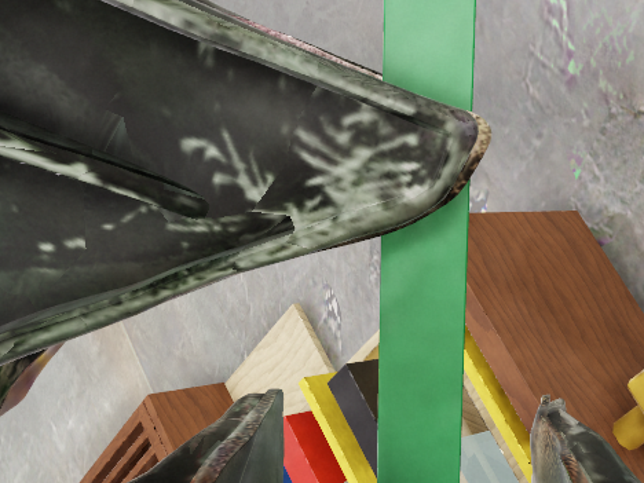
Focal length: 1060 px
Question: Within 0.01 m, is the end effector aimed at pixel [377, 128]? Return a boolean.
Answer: false

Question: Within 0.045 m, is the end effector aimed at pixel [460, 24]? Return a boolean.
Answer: true

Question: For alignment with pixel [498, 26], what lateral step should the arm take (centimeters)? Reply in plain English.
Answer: The horizontal offset in the image from the tool tip to pixel [498, 26] is 2.0 cm right.

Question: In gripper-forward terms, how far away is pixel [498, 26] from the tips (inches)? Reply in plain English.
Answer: Measured along the approach axis, the fingertips are short of pixel [498, 26] by 9.6 in.

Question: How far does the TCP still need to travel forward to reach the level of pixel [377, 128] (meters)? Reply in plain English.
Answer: Measured along the approach axis, the fingertips are short of pixel [377, 128] by 0.020 m.

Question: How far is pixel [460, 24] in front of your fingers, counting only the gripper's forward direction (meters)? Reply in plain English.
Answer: Projected onto the approach axis, the distance from the fingertips to pixel [460, 24] comes to 0.034 m.

